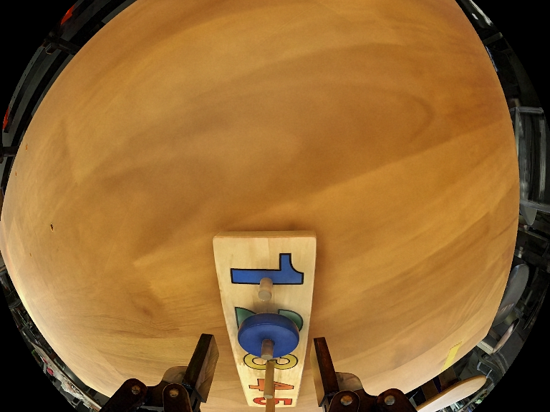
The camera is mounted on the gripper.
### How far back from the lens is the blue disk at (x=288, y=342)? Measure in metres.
0.098

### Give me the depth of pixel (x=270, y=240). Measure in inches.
3.8

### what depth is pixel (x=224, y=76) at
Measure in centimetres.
9.1

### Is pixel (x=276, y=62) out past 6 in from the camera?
no

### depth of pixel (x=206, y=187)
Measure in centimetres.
10.4

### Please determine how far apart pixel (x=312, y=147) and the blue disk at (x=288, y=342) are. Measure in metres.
0.113

